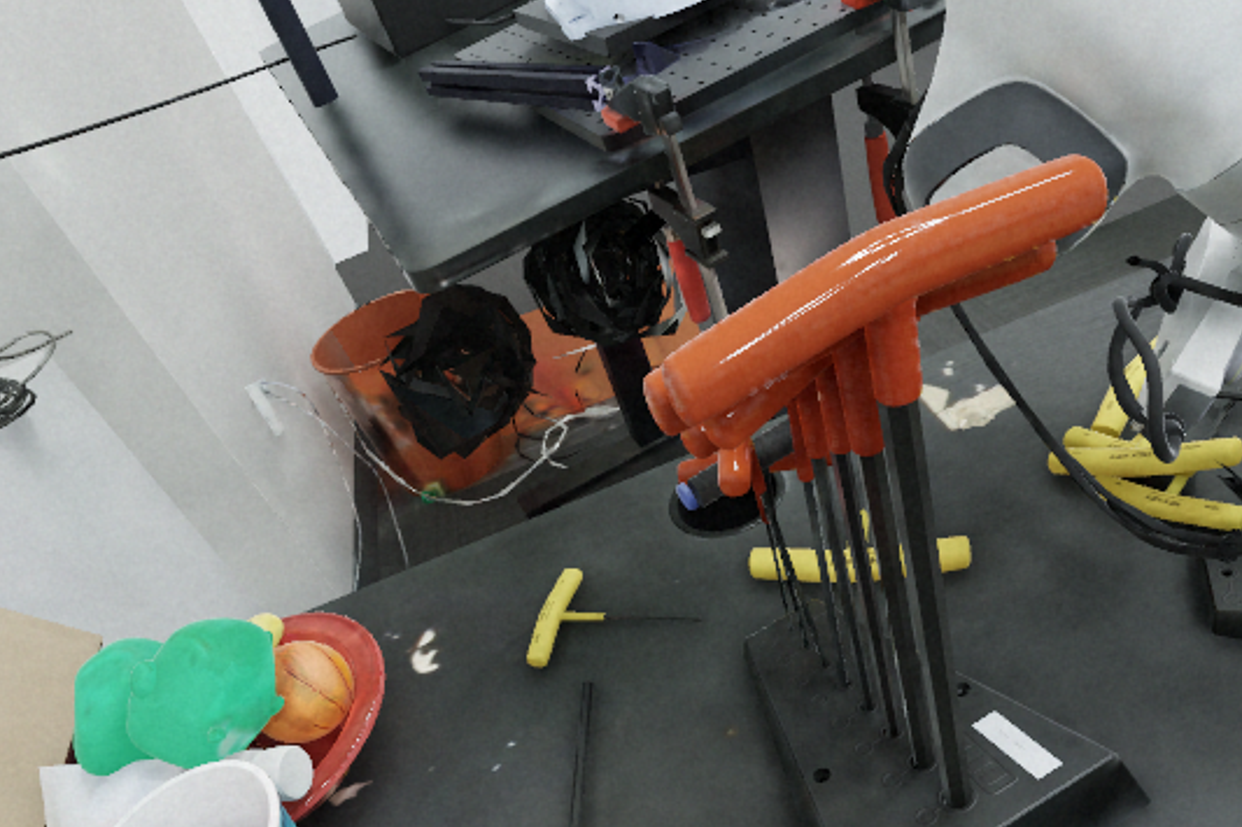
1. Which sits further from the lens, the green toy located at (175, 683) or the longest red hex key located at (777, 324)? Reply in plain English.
I think the green toy.
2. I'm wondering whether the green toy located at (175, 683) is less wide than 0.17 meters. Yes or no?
yes
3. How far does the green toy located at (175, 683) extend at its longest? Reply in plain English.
It measures roughly 0.113 meters.
